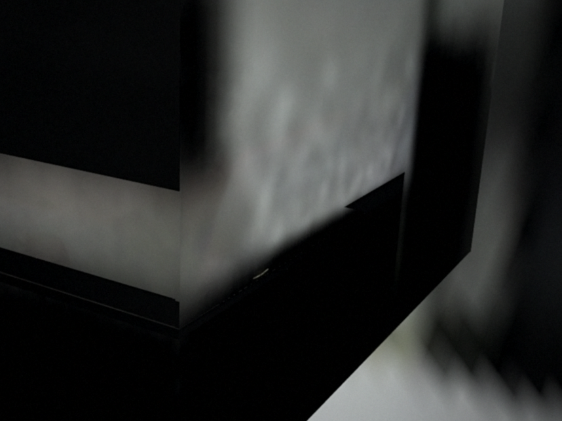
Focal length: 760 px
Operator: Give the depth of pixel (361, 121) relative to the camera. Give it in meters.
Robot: 3.55
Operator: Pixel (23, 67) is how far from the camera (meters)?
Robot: 2.55
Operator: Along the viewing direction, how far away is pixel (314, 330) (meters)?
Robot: 3.52
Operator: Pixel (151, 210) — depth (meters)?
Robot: 2.43
